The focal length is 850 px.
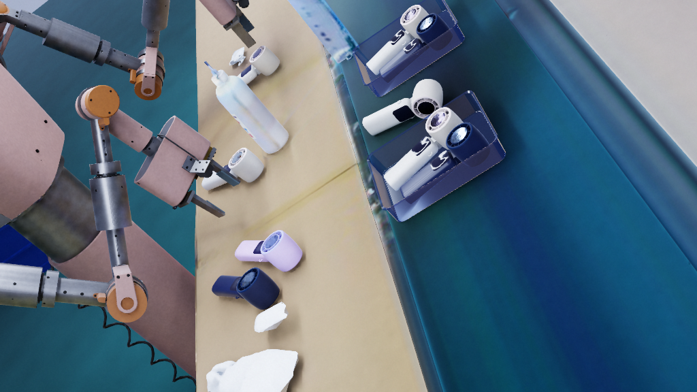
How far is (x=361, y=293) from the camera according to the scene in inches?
52.55

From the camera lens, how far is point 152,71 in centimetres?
198.1

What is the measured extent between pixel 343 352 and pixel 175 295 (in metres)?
0.682

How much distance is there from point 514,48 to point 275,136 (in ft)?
1.725

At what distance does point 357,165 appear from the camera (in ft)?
5.192

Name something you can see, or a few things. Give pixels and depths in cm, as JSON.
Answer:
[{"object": "white handheld fan", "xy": [246, 161], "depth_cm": 173.2}, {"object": "dark blue handheld fan", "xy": [227, 286], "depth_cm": 150.5}]

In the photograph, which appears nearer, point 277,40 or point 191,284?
point 191,284

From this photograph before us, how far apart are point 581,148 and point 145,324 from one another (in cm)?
103.2

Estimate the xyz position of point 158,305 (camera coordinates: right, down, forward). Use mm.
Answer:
(-407, 235, 1823)

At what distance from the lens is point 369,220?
4.753 feet

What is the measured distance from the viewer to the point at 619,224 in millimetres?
1133

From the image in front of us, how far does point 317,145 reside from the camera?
171.1 cm

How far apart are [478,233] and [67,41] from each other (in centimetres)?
112.7

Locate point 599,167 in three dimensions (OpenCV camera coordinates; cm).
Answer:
(36.0, -4.2, 122.4)

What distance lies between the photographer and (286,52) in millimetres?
2094

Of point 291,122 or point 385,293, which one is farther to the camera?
point 291,122

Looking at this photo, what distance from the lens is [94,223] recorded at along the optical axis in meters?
1.721

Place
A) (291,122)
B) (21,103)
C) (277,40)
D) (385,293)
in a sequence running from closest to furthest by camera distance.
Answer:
(385,293), (21,103), (291,122), (277,40)
